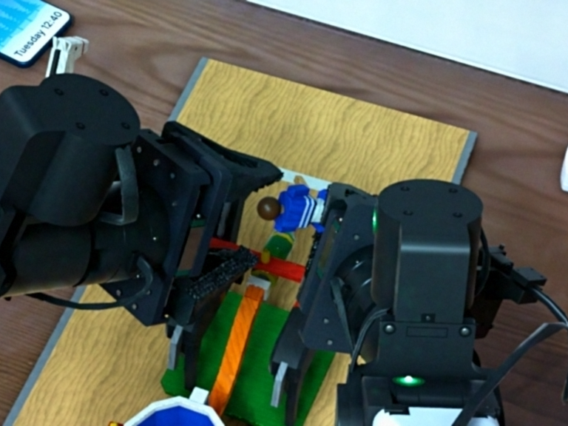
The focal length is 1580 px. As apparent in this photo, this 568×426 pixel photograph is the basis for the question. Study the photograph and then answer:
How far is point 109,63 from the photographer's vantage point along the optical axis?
140.3 centimetres

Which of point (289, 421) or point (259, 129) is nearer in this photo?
point (289, 421)

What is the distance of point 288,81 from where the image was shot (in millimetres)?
1388

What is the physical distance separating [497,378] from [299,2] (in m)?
0.716

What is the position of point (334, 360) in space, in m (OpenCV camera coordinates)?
(0.039, 0.113, 1.203)

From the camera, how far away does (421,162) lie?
1.334 m

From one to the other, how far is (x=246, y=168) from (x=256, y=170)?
0.070 ft

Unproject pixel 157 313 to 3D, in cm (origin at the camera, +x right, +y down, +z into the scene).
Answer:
(-7.4, 5.9, 92.4)

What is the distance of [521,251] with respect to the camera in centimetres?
128.6

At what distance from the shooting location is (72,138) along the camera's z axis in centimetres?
79.4

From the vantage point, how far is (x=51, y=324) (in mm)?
1222

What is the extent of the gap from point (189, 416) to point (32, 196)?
0.306 m

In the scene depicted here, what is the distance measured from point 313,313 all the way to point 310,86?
1.538 feet

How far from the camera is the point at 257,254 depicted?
1.131 m

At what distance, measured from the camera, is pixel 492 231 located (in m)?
1.298

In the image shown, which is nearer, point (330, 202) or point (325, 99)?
point (330, 202)

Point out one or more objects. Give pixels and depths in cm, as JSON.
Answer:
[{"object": "white horse", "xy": [65, 61], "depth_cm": 123.4}, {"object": "orange pole", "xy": [254, 288], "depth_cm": 112.7}]

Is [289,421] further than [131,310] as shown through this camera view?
Yes
